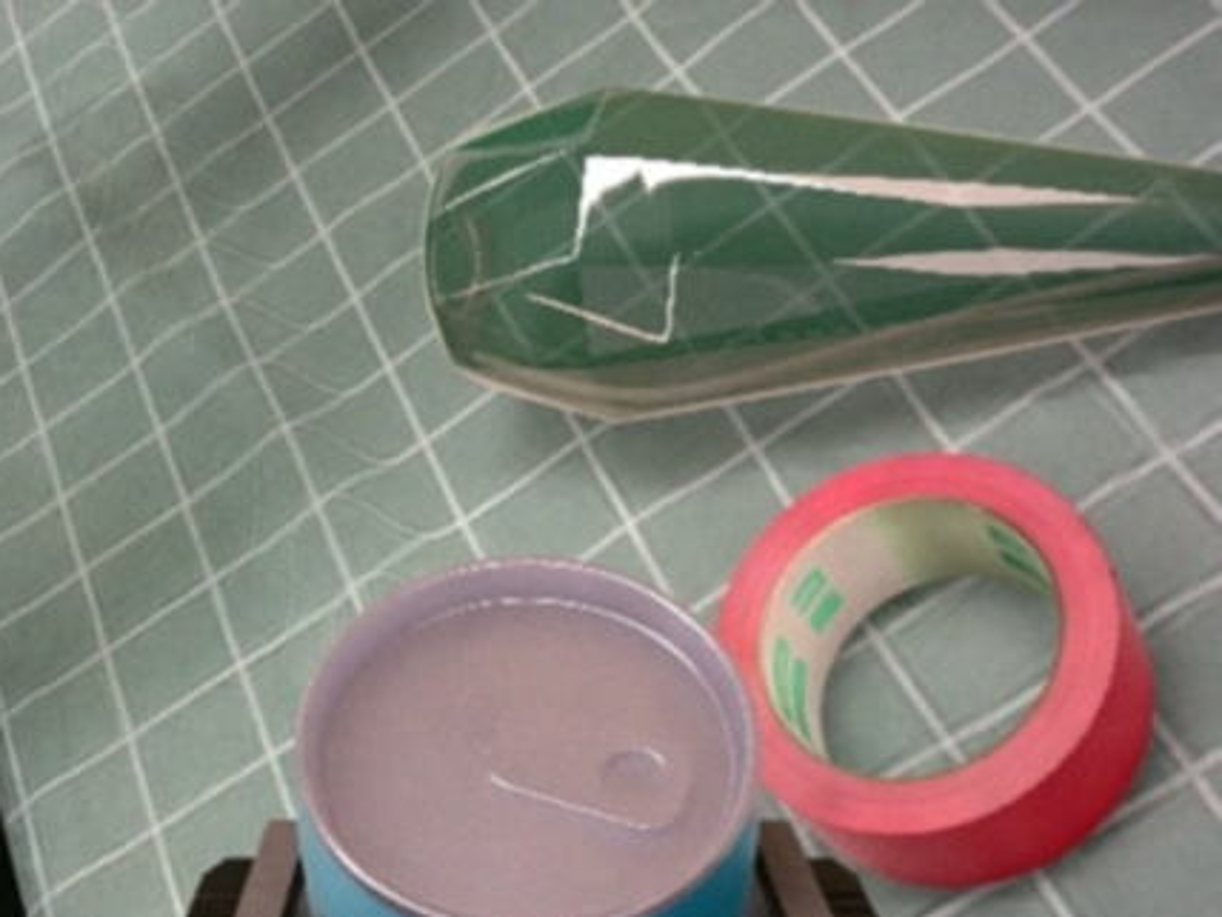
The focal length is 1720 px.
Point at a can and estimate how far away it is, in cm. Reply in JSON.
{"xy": [463, 769], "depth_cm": 18.4}
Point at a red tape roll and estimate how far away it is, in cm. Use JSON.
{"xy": [952, 521], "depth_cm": 44.2}
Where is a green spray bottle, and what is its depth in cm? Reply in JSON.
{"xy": [555, 232], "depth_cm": 47.0}
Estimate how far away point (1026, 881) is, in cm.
42.9
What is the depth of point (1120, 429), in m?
0.47
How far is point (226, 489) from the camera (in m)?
0.62
